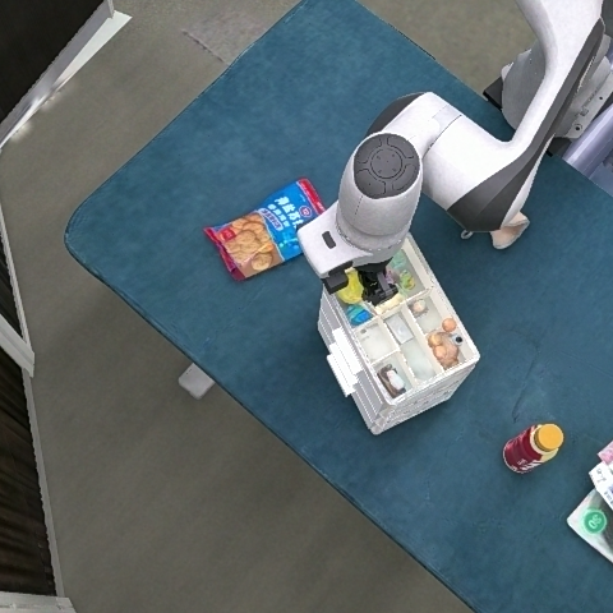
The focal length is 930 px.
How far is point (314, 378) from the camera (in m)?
1.499
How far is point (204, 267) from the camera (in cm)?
154.9
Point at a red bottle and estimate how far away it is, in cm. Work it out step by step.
Pixel: (517, 451)
Edge pixels: (518, 436), (537, 464)
Apparent size = √((537 − 518)² + (464 − 436)²) = 34 px
Physical size ≈ 4.9 cm
Depth = focal length × physical size ÷ apparent size = 930 × 4.9 ÷ 34 = 134.0 cm
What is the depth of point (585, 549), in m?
1.437
